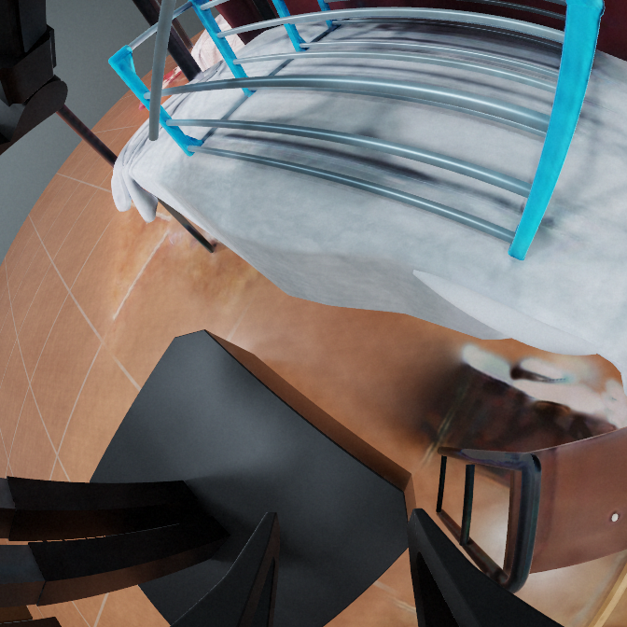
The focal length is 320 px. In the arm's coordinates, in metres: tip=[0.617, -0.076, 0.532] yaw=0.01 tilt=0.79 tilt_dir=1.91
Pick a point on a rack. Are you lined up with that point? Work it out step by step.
Rack: pixel (169, 0)
Going straight down, the gripper lands at: (416, 444)
Error right in the image: about -0.106 m
Error up in the image: about 0.318 m
Image right, in the arm's axes = (cos(yaw), sin(yaw)) = (cos(0.01), sin(0.01)) = (1.000, 0.010)
Image up, in the arm's axes = (-sin(yaw), cos(yaw)) = (-0.010, 1.000)
Move = error right * image right + error up * image up = -0.106 * (1.000, 0.010) + 0.318 * (-0.010, 1.000) = (-0.109, 0.317) m
New position = tip + move = (0.617, -0.076) + (-0.109, 0.317) = (0.508, 0.241) m
Length of the move = sqrt((-0.109)^2 + 0.317^2) = 0.335 m
Lined up (within 0.02 m)? 0.335 >= 0.02, so no
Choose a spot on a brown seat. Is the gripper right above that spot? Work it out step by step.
Brown seat: pixel (541, 522)
Going straight down, the gripper lands at: (416, 444)
Error right in the image: about 0.160 m
Error up in the image: about -0.099 m
Image right, in the arm's axes = (cos(yaw), sin(yaw)) = (cos(0.01), sin(0.01)) = (1.000, 0.010)
Image up, in the arm's axes = (-sin(yaw), cos(yaw)) = (-0.010, 1.000)
Move = error right * image right + error up * image up = 0.160 * (1.000, 0.010) + (-0.099) * (-0.010, 1.000) = (0.161, -0.097) m
New position = tip + move = (0.617, -0.076) + (0.161, -0.097) = (0.778, -0.173) m
Length of the move = sqrt(0.161^2 + (-0.097)^2) = 0.188 m
Lined up (within 0.02 m)? 0.188 >= 0.02, so no
